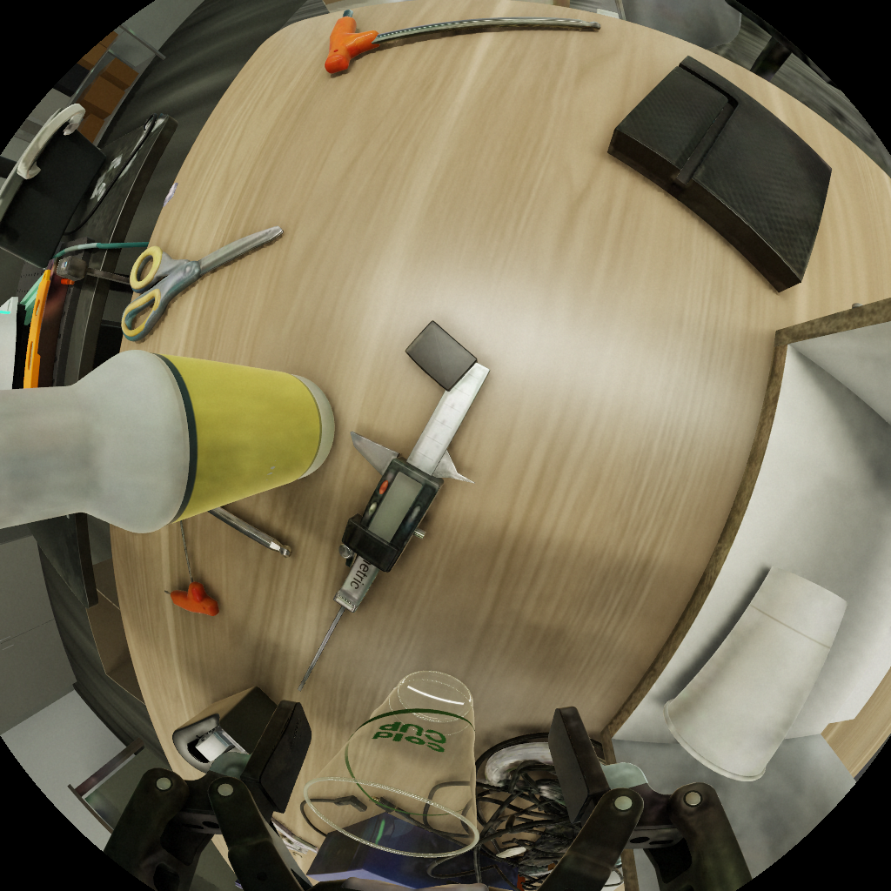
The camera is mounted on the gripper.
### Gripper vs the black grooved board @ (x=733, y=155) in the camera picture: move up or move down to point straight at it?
Up

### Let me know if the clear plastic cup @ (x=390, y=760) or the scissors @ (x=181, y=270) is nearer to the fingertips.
The clear plastic cup

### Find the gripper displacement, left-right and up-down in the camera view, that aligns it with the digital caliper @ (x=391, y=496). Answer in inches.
0.9 inches left, 2.1 inches up

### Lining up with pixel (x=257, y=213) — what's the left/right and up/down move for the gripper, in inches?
5.4 inches left, 9.9 inches up

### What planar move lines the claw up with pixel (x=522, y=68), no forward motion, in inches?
2.5 inches right, 14.5 inches up

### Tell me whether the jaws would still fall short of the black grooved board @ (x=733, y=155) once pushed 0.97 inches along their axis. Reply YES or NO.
YES

